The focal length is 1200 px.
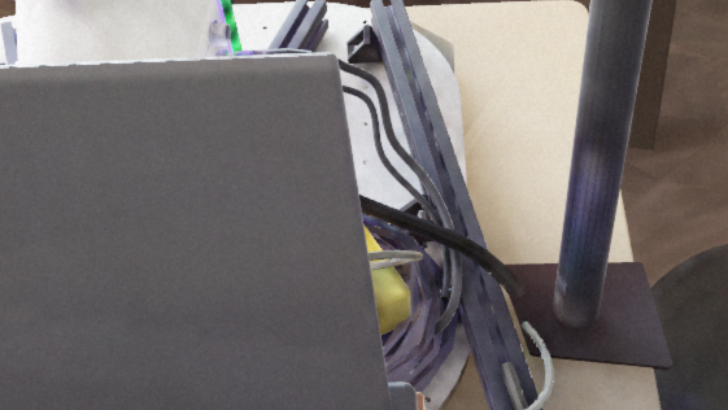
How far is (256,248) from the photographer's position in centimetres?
49.3

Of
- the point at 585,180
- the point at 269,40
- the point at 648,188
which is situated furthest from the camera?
the point at 648,188

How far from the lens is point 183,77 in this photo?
438mm

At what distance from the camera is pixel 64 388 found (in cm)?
55.5

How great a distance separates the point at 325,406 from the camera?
559mm

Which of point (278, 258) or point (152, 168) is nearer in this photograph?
point (152, 168)

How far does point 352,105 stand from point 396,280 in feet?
0.727

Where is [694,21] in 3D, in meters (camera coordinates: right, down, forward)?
(0.572, -0.318, 2.086)

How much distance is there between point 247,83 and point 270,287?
10.5 centimetres

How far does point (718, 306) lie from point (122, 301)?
739 millimetres

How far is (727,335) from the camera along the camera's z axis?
3.568 ft

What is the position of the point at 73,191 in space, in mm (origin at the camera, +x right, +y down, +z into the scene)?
(-115, -5, 475)

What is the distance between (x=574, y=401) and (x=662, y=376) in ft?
1.216

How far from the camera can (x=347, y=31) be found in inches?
37.72

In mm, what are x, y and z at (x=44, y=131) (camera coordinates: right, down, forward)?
(-121, -28, 456)

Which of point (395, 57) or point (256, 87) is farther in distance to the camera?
point (395, 57)

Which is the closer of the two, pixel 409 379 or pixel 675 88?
pixel 409 379

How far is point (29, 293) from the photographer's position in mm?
514

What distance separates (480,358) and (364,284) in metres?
0.219

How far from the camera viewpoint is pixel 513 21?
3.181 feet

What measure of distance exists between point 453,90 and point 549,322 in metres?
0.221

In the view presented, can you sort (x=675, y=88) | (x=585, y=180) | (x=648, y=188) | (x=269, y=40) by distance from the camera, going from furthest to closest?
(x=675, y=88) → (x=648, y=188) → (x=269, y=40) → (x=585, y=180)

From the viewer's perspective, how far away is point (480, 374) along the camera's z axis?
71.6cm
